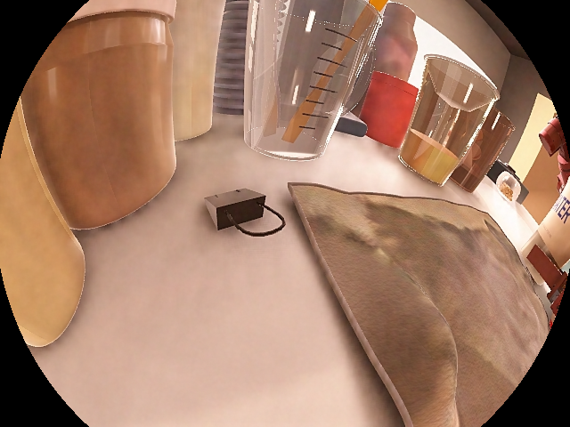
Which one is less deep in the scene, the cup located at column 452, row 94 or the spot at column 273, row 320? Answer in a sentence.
When the cup located at column 452, row 94 and the spot at column 273, row 320 are compared by distance to the camera, the closer is the spot at column 273, row 320.

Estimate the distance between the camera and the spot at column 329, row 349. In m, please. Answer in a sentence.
In this image, the depth of the spot at column 329, row 349 is roughly 0.058 m.

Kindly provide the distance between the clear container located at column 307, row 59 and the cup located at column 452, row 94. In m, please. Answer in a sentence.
Measured point to point, the clear container located at column 307, row 59 and the cup located at column 452, row 94 are 0.164 m apart.

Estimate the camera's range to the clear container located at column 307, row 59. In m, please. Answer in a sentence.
From the lens, the clear container located at column 307, row 59 is about 0.094 m away.

